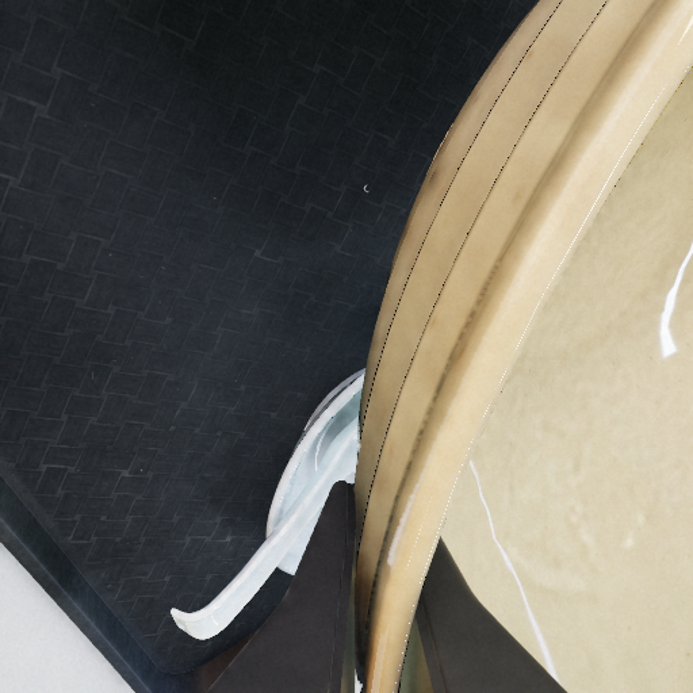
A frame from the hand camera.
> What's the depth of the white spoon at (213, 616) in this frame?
around 28.6 centimetres
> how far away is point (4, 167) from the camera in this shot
around 21.9 centimetres
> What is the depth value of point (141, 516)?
around 31.6 centimetres
